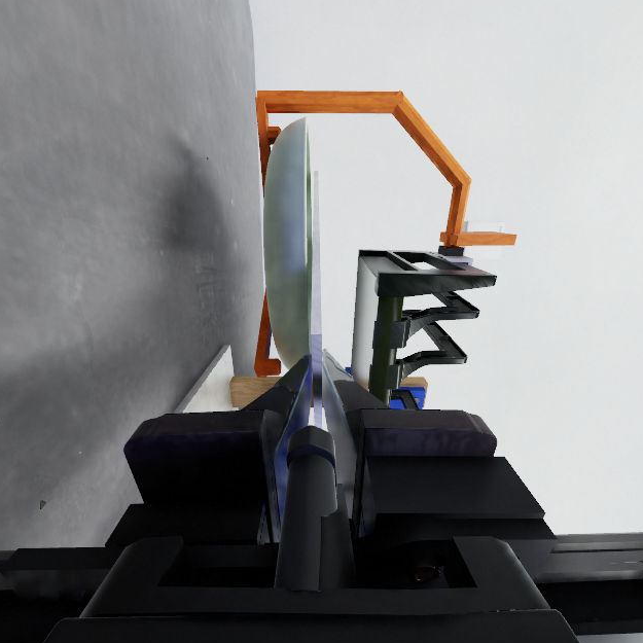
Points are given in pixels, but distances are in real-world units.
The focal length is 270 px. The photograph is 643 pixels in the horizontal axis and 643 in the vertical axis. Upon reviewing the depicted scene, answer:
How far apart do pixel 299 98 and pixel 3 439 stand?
23.5 centimetres

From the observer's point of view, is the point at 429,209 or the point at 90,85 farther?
the point at 429,209

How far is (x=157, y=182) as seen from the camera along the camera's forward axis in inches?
8.34

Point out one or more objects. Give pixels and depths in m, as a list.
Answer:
- orange bent rod (390, 101): 0.174 m
- black plate rack (380, 353): 0.194 m

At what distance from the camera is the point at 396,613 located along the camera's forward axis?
2.9 centimetres

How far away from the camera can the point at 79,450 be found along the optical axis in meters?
0.146

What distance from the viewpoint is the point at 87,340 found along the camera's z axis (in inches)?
5.92

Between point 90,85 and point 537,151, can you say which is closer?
point 90,85

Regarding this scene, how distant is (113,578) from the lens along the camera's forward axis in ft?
0.109

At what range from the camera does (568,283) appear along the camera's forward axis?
631 millimetres

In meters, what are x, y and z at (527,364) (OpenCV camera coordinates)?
(0.527, 0.109, 0.679)

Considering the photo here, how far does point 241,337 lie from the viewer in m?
0.442

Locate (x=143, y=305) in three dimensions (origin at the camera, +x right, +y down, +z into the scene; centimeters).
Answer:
(-13.0, -1.3, 19.7)

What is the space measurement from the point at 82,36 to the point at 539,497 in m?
1.191

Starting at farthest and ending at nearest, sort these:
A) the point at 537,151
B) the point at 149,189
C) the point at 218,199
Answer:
the point at 537,151 > the point at 218,199 > the point at 149,189

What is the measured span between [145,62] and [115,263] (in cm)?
15.6

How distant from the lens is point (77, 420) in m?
0.145

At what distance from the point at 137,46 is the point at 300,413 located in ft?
0.891
